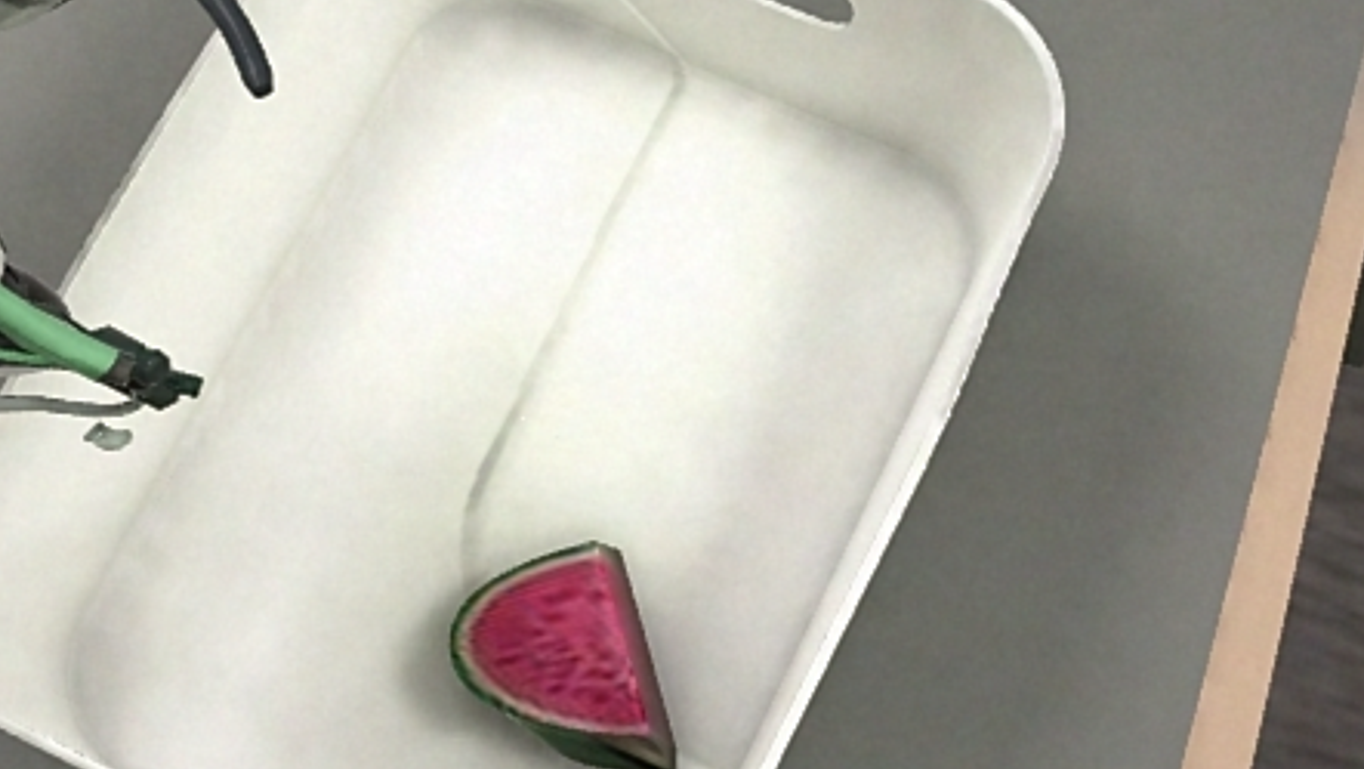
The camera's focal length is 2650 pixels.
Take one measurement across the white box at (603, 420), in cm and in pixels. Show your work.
True size ≈ 21.7 cm
Edges: (123, 180), (879, 558)
Apparent size = sqrt((879 - 123)^2 + (558 - 180)^2) = 845 px
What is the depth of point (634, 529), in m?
0.73
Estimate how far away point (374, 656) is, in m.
0.72
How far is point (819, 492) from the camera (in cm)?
72.6
